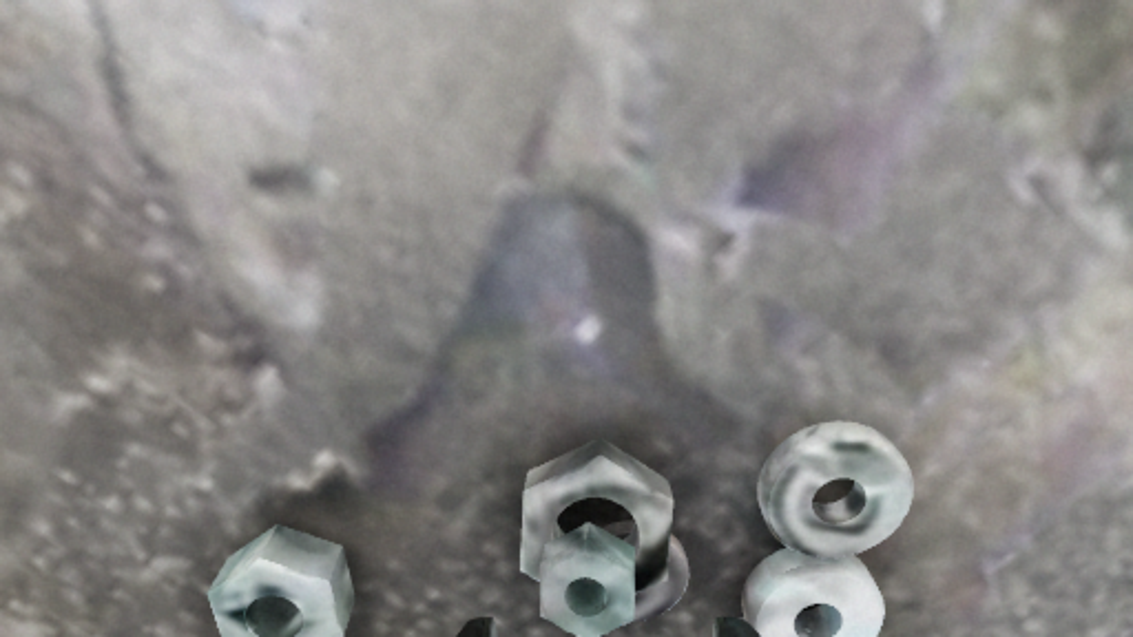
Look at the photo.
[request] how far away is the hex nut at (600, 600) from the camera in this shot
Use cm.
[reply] 10.3 centimeters
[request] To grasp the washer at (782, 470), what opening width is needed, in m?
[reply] 0.023 meters
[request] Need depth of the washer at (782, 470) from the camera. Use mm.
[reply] 109 millimeters
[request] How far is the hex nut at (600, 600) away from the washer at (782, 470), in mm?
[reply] 33 millimeters
